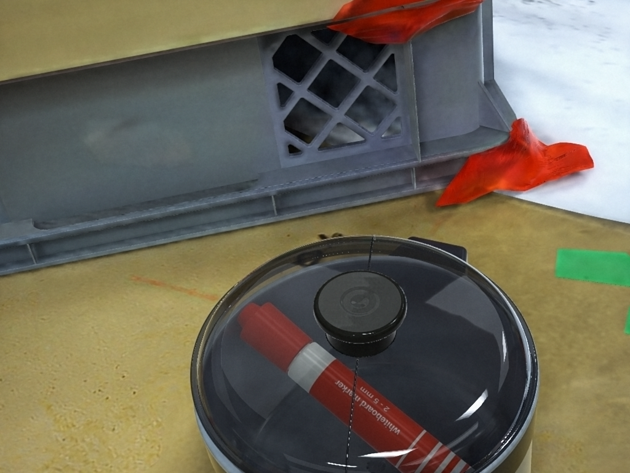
Q1. Range to the transparent pot lid @ (x=336, y=392), in cm?
A1. 34.3

Q2. Range to pixel (x=227, y=5), in cm?
A2. 45.5

Q3. Range to pixel (x=99, y=170), in cm?
A3. 52.3

Q4. Range to pixel (x=464, y=201), in cm?
A4. 53.0

Q5. Range to pixel (x=42, y=72), in cm?
A5. 46.1

Q6. Range to pixel (x=98, y=438), in cm?
A6. 44.5

